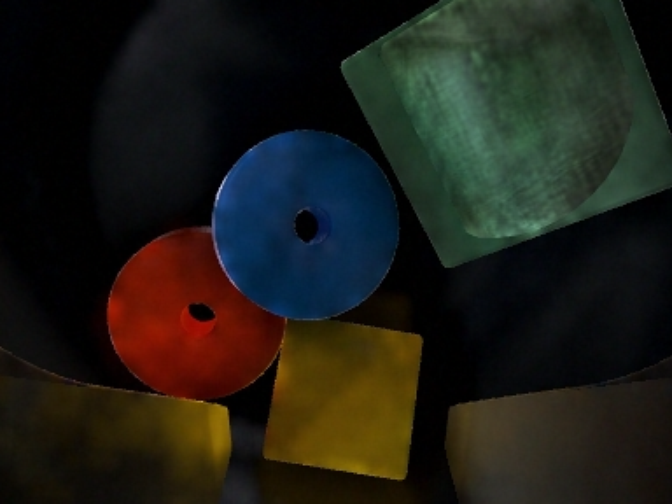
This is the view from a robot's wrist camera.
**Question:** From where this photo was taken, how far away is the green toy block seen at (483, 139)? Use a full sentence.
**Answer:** The depth of the green toy block seen at (483, 139) is 7.8 cm.

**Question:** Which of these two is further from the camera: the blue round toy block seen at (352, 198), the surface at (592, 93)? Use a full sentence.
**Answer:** Comparing the blue round toy block seen at (352, 198) with the surface at (592, 93), the object at greater depth is the blue round toy block seen at (352, 198).

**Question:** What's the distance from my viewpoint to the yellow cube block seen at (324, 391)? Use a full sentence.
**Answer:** The distance between the lens and the yellow cube block seen at (324, 391) is 10.5 cm.

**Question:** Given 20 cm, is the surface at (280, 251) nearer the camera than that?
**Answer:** yep

